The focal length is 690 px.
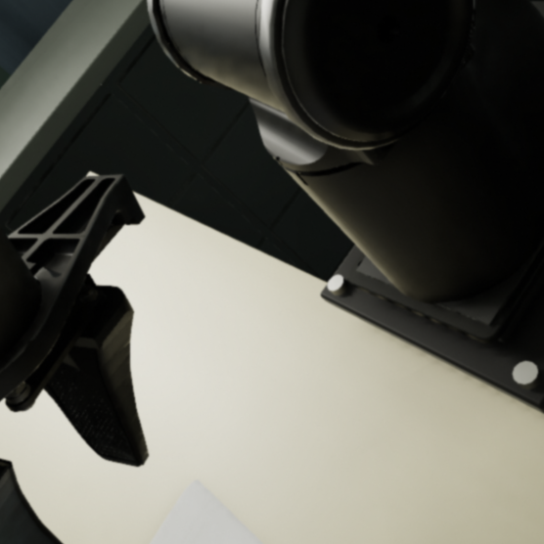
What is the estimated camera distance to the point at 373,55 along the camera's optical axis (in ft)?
0.562

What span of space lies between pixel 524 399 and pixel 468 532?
5.3cm

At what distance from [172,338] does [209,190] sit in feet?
1.952

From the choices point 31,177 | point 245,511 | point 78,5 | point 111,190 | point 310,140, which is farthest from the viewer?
point 78,5

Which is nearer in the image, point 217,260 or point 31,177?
point 217,260

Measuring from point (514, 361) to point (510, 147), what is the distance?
3.02 inches

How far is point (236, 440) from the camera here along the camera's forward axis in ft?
1.113

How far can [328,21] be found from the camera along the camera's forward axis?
0.162m

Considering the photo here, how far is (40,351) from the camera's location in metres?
0.188

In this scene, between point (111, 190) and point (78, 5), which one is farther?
point (78, 5)

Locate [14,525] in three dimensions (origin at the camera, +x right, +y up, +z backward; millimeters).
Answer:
(-75, -74, -199)

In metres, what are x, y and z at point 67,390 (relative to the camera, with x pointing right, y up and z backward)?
(-0.074, -0.043, -0.247)

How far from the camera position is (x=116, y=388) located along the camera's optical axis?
237 mm

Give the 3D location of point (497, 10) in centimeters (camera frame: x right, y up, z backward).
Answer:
(7.3, 8.5, -22.4)

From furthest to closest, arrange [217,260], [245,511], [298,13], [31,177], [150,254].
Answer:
[31,177] → [150,254] → [217,260] → [245,511] → [298,13]

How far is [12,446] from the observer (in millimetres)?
457

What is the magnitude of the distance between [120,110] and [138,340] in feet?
1.710

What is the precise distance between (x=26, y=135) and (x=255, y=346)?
1.889 ft

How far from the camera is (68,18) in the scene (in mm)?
994

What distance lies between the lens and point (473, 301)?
0.256 m

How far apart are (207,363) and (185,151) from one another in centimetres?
62.8

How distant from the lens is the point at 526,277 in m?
0.250
